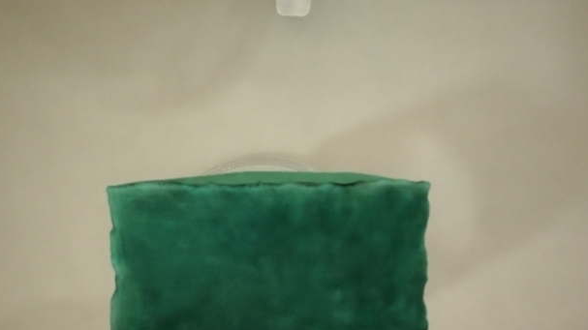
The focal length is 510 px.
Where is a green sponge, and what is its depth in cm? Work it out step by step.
Pixel: (292, 281)
Opposite edges: (112, 294), (424, 294)
Size in pixels = 424 - 112 = 312 px
True size ≈ 5.8 cm
Distance from the camera = focal length × true size / size in pixels = 510 × 5.8 / 312 = 9.5 cm
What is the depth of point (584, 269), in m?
0.211
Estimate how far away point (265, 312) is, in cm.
9.5
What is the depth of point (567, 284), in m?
0.211
